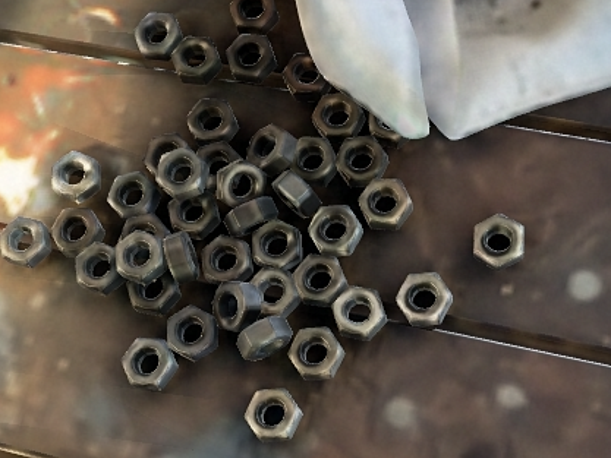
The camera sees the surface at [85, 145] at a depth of 354 millimetres.
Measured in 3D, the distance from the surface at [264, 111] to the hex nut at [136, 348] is 79 millimetres.
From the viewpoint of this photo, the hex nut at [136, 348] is 323 millimetres away.
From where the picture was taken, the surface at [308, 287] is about 322 millimetres away.
